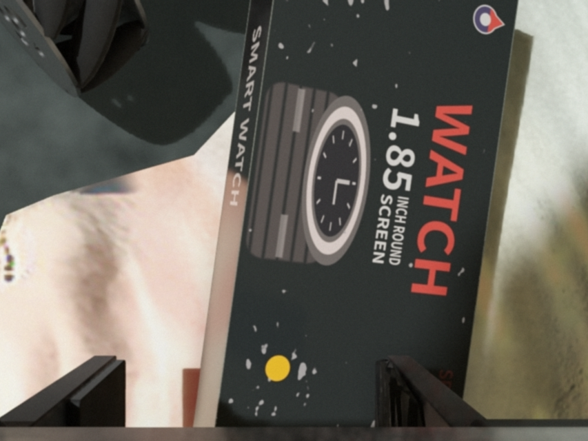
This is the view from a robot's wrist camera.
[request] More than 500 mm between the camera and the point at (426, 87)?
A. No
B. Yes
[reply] A.
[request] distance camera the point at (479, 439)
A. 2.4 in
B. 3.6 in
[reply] B.
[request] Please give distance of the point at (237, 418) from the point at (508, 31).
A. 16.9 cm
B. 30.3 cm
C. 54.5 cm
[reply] A.
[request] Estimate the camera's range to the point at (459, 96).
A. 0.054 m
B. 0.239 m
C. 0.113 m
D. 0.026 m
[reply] B.
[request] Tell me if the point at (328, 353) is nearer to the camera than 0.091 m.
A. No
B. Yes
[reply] A.
